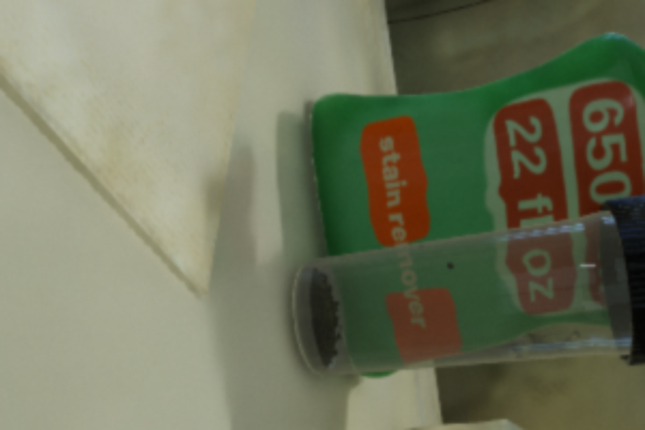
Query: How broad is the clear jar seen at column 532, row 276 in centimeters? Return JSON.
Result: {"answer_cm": 4.0}
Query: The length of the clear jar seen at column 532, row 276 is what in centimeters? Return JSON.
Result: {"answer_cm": 9.5}
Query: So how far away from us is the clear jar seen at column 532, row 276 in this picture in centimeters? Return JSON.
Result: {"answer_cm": 17.2}
